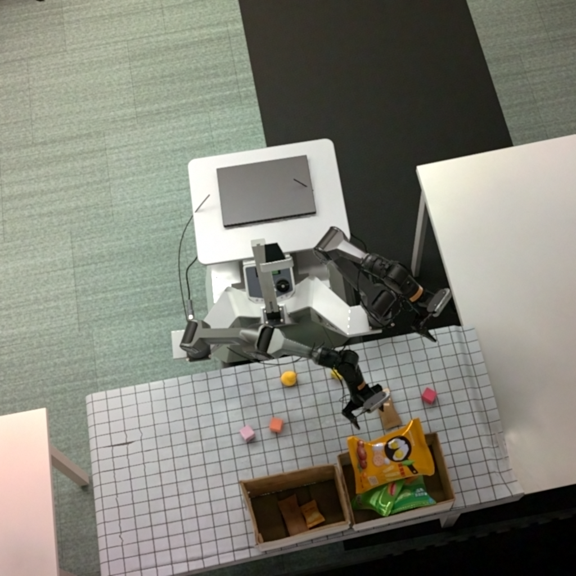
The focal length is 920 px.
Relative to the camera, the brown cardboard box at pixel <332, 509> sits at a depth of 2.80 metres.
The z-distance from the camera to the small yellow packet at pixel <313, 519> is 2.78 metres.
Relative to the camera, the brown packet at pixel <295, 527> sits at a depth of 2.77 metres.
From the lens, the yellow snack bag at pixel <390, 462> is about 2.65 metres away.
